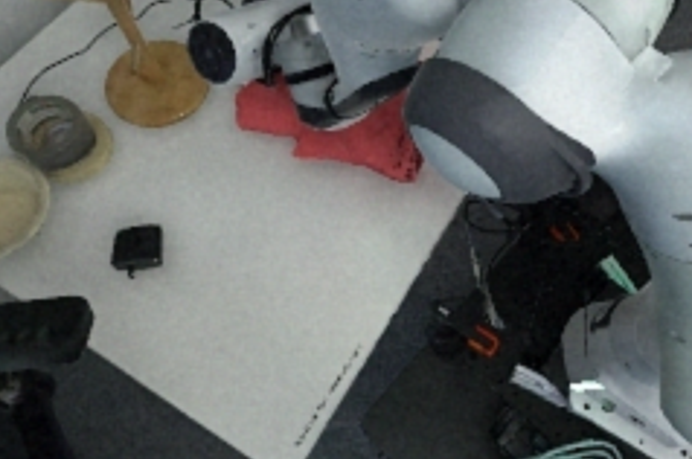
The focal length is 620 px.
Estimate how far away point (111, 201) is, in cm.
93.5
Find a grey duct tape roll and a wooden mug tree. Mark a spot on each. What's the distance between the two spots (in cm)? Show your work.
Grey duct tape roll: at (27, 111), depth ≈ 90.8 cm
Wooden mug tree: at (164, 94), depth ≈ 100.6 cm
Offset in the image plane ≈ 16.2 cm
Depth offset = 100.6 − 90.8 = 9.8 cm
Distance = √(offset in the image plane² + depth offset²) = √(16.2² + 9.8²) = 18.9 cm
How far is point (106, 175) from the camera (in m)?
0.95
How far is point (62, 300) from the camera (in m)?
0.38
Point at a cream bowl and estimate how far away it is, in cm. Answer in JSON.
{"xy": [4, 204], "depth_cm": 91.5}
